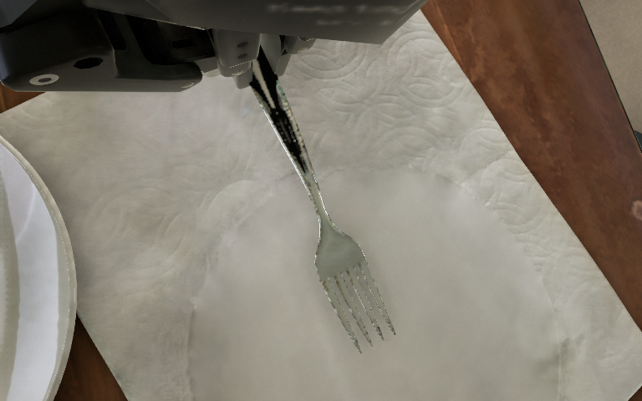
A straight line from the spot at pixel (568, 323) to the silver fork located at (333, 255) would be 7.0 inches long.
From where the picture was taken, the spot at pixel (256, 297) is about 8.0 inches away.
The depth at the silver fork located at (333, 255) is 6.5 inches.
Subtracting the depth of the spot at pixel (100, 63) from that of the spot at pixel (524, 7) gives 7.6 inches.
